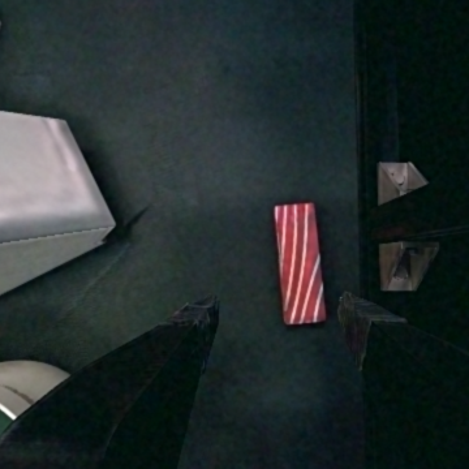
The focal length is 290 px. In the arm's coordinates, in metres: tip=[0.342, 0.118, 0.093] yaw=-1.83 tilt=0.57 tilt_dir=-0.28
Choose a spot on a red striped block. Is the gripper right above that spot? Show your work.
Red striped block: at (300, 228)
Where the gripper would land: (270, 286)
Offset right in the picture ≈ 0.018 m
Offset up in the picture ≈ 0.038 m
Picture right, in the arm's axes = (cos(yaw), sin(yaw)) = (cos(-1.83), sin(-1.83)) = (-0.256, -0.967)
Picture up, in the arm's axes = (-sin(yaw), cos(yaw)) = (0.967, -0.256)
Move = offset right * picture right + offset up * picture up = 0.018 * (-0.256, -0.967) + 0.038 * (0.967, -0.256) = (0.032, -0.027) m
Target = tip + move = (0.342, 0.118) + (0.032, -0.027) = (0.374, 0.091) m
Distance to move = sqrt(0.032^2 + (-0.027)^2) = 0.042 m
Lined up (within 0.02 m)? 0.042 >= 0.02, so no
